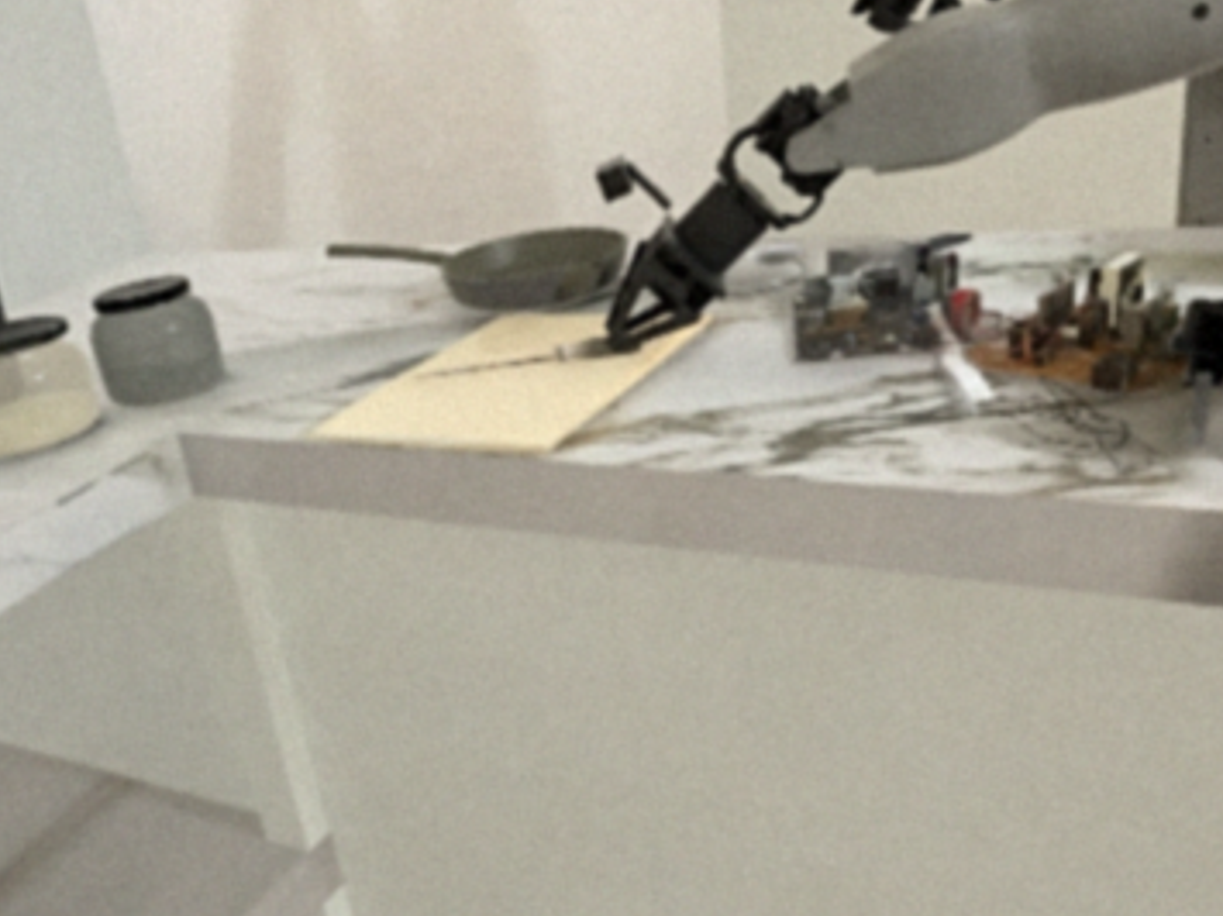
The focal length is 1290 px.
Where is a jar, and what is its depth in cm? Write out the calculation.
Location: (156, 318)
Endpoints: (140, 283), (170, 402)
Size in the image = sqrt((170 - 140)^2 + (402 - 283)^2) = 123 px
Actual size ≈ 11.5 cm
Depth = focal length * actual size / size in the image = 1290 * 11.5 / 123 = 120.6 cm
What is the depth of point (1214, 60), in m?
0.886
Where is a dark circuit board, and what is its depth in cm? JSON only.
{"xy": [893, 280], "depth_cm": 111.9}
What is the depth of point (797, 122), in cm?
97.3
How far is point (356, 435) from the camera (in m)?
1.026
